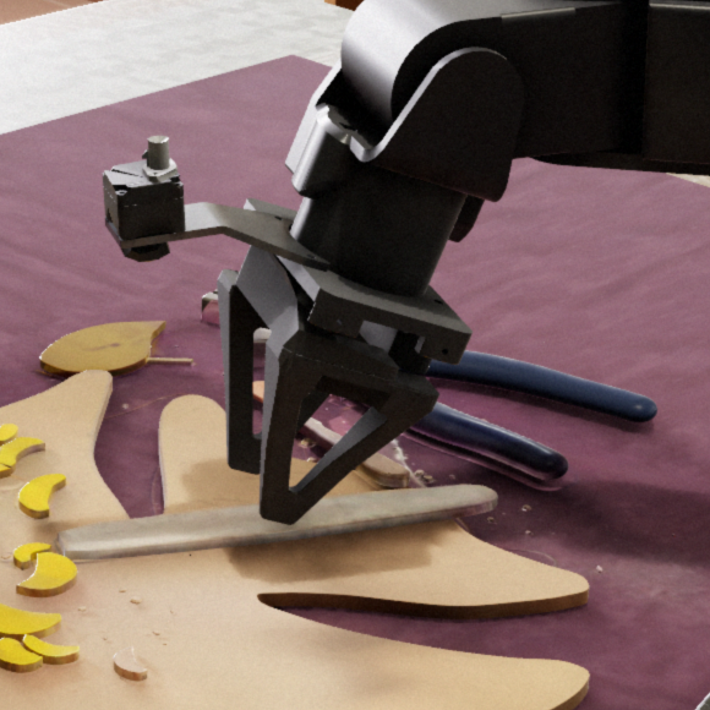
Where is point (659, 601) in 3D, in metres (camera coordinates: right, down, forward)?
(0.116, 0.094, 1.007)

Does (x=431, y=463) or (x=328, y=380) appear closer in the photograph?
(x=328, y=380)

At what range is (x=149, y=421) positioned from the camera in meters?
1.133

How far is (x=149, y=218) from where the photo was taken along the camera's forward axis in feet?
3.134

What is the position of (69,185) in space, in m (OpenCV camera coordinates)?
(-0.153, -0.090, 1.400)

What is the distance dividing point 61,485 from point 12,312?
200 millimetres

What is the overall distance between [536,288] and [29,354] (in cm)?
26.0

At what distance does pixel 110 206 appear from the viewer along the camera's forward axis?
37.87 inches

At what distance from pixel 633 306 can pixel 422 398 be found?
1.034ft

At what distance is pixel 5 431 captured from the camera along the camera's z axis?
1.093 m

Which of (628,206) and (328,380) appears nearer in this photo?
(328,380)

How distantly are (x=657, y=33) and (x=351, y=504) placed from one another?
0.741 feet

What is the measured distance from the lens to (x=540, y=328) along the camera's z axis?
1248 mm

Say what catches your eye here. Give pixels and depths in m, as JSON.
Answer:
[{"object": "blue handled pliers", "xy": [536, 377], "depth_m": 1.166}, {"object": "long flat whitish strip", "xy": [209, 533], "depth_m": 1.017}]

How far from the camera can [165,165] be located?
0.956 metres

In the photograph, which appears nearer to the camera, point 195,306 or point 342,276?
point 342,276

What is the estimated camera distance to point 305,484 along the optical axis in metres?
1.007

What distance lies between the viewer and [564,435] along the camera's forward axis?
1.140m
